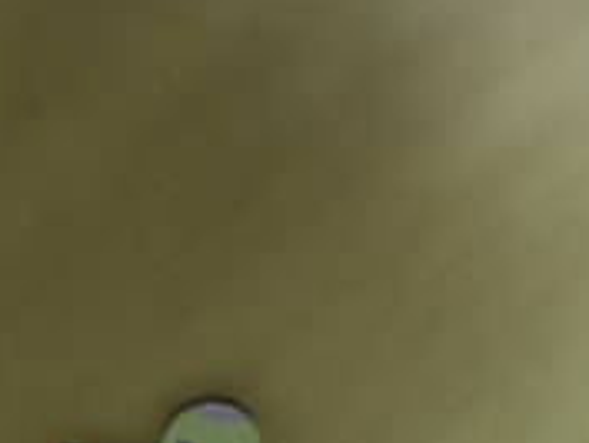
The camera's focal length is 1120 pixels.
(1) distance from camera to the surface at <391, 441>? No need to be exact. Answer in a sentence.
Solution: In camera coordinates, the surface at <391, 441> has a depth of 17 centimeters.
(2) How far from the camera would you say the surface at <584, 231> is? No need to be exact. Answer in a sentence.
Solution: From the lens, the surface at <584, 231> is about 16 centimeters away.
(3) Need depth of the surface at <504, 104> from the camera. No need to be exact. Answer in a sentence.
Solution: In camera coordinates, the surface at <504, 104> has a depth of 15 centimeters.
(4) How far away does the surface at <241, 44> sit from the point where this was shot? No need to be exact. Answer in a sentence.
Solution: Relative to the camera, the surface at <241, 44> sits at a depth of 14 centimeters.
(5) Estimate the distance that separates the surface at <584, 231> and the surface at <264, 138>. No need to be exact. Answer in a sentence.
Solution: From the surface at <584, 231> to the surface at <264, 138> it is 5 centimeters.
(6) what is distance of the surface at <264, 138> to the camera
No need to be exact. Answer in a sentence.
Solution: The distance from the camera to the surface at <264, 138> is 15 centimeters.
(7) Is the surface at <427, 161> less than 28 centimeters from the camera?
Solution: Yes
